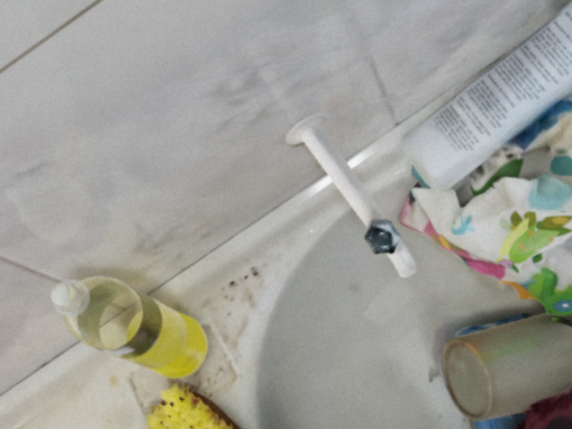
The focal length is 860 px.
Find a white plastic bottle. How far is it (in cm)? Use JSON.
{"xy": [452, 151], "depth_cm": 76.4}
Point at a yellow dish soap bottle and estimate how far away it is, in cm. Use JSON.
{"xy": [183, 341], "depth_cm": 77.0}
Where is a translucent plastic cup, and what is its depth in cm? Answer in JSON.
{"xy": [537, 350], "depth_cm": 76.4}
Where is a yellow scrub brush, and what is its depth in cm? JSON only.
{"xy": [180, 428], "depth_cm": 77.6}
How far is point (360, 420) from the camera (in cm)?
88.8
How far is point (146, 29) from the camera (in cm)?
53.3
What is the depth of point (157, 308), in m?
0.727
